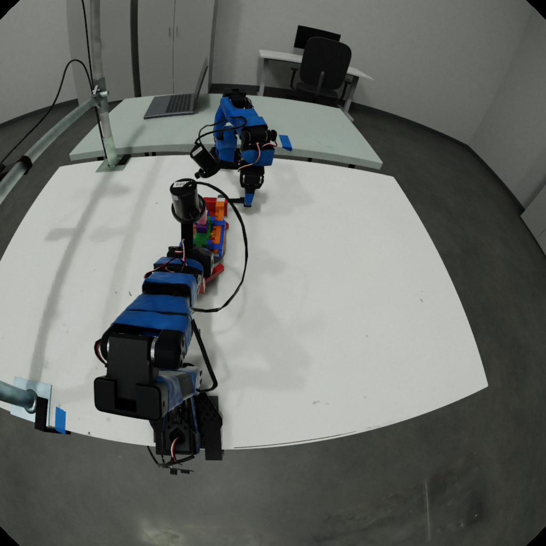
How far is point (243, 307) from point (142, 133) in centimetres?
80.5

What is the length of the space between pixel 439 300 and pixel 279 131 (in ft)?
2.651

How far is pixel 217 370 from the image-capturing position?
38.5 centimetres

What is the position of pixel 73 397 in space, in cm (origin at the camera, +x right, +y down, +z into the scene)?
(-33.4, 20.9, 30.3)

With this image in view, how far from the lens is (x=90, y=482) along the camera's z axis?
25.32 inches

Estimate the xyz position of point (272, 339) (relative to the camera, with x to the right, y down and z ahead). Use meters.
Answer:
(-0.001, 0.114, 0.430)

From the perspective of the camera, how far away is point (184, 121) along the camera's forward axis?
2.820 feet

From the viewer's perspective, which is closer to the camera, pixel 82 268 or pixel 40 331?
pixel 40 331

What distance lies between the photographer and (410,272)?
572 mm

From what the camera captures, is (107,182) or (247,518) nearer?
(107,182)

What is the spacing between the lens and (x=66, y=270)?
43.1 cm

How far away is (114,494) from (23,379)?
85.2 centimetres

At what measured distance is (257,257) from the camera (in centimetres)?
52.5

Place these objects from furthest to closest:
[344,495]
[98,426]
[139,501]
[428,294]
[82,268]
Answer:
[344,495], [139,501], [428,294], [82,268], [98,426]

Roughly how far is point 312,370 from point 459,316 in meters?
0.421

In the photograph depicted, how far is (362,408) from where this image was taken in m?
0.377

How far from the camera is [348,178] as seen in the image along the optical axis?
0.762 m

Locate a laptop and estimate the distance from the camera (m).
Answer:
[161,108], 0.905 m
